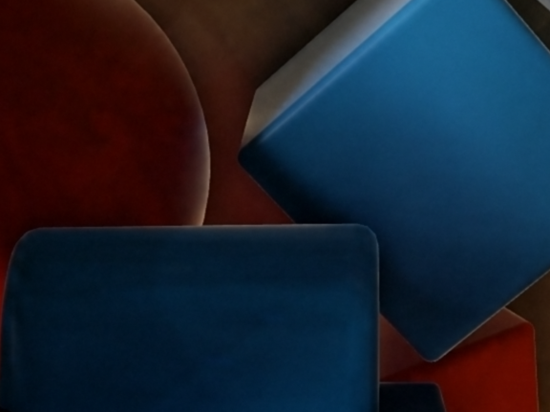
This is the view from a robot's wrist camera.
The actual distance between the point at [483, 276] and the point at [210, 132] is close to 56 millimetres.
As far as I can tell, the point at [348, 51] is 116 millimetres from the camera.
Of the point at [298, 321] and the point at [473, 103], the lower depth value goes to the point at [298, 321].
The distance between the lens and the point at [393, 252] is 117 millimetres.
Seen from the camera, the point at [483, 276] lies at a depth of 118 millimetres.
A string stretched from the point at [348, 51] to the point at [473, 103] would measure 13 millimetres.
The estimated depth of the point at [523, 269] from the camera is 118 millimetres.
The point at [210, 132] lies at roughly 162 millimetres from the camera.
